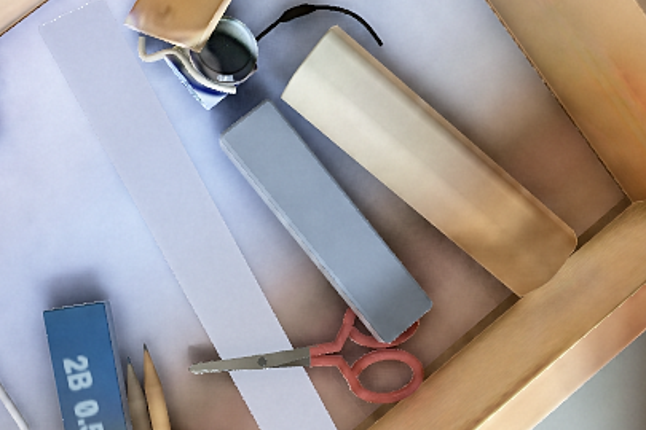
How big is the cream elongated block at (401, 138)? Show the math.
Actual span ≈ 12.5 cm
Edges: (305, 58), (558, 270)
Apparent span = √((558 - 305)² + (270 - 58)²) = 330 px
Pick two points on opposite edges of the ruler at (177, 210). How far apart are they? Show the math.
Actual span ≈ 15.3 cm
Edges: (69, 11), (255, 355)
Apparent span = √((255 - 69)² + (355 - 11)²) = 391 px
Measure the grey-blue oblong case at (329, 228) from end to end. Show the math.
Actual span ≈ 10.5 cm
Edges: (241, 118), (408, 326)
Apparent span = √((408 - 241)² + (326 - 118)²) = 267 px
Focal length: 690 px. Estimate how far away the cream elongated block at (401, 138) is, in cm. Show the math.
Depth = focal length · actual span / apparent span = 690 · 12.5 / 330 = 26.1 cm
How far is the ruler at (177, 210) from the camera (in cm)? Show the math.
Depth = focal length · actual span / apparent span = 690 · 15.3 / 391 = 27.0 cm
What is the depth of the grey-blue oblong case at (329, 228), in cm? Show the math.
Depth = focal length · actual span / apparent span = 690 · 10.5 / 267 = 27.1 cm
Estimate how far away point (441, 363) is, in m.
0.305
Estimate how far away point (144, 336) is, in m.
0.283
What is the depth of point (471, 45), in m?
0.296
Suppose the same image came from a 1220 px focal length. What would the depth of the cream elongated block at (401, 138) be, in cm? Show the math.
Depth = focal length · actual span / apparent span = 1220 · 12.5 / 330 = 46.2 cm
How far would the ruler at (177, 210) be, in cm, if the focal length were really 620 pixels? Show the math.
Depth = focal length · actual span / apparent span = 620 · 15.3 / 391 = 24.3 cm
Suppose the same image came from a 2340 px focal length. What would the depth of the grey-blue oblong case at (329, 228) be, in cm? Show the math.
Depth = focal length · actual span / apparent span = 2340 · 10.5 / 267 = 92.0 cm
